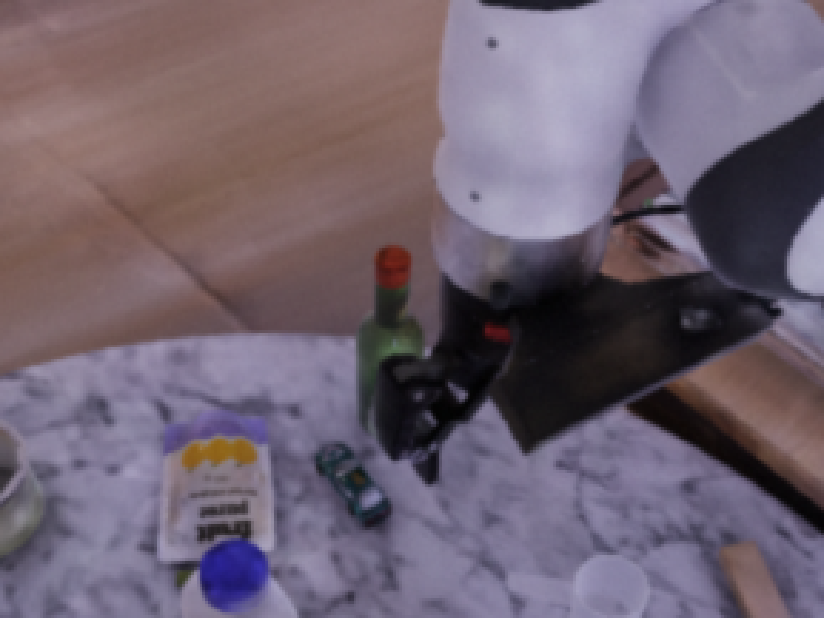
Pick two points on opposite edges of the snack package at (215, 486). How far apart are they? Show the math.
True span ≈ 7.5 cm
Opposite edges: (162, 486), (270, 486)
Apparent span = 270 - 162 = 108 px
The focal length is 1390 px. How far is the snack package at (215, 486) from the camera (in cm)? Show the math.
Distance from the camera = focal length × true span / apparent span = 1390 × 7.5 / 108 = 96.5 cm
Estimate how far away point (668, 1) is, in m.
0.588
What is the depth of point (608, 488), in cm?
99.6
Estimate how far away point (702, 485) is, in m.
1.000
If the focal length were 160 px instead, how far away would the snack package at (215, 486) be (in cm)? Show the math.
Distance from the camera = focal length × true span / apparent span = 160 × 7.5 / 108 = 11.1 cm
